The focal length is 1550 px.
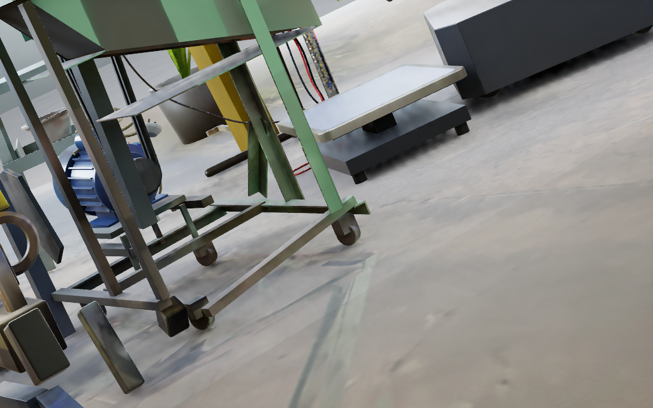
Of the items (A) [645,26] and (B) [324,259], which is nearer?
(B) [324,259]

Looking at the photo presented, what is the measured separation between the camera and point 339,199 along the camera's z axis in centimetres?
325.7

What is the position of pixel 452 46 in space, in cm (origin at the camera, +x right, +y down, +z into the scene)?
(34.0, -42.6, 417.2)

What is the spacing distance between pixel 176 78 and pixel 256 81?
422mm

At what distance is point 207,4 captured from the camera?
3.186 m

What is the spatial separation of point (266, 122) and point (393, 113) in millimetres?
870

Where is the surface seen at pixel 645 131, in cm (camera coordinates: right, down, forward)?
(67.3, -15.3, 326.0)

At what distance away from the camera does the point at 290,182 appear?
3558 mm

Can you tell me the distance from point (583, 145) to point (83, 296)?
1156 millimetres

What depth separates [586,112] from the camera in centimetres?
366.0

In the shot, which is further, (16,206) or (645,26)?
(645,26)

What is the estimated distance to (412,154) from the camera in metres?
4.032

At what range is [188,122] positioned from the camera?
19.217ft

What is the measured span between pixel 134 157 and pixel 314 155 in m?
0.549

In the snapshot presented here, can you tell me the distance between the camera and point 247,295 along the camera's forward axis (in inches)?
130.96

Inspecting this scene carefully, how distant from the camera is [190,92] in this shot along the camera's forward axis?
581.0cm

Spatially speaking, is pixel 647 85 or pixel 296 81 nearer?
pixel 647 85
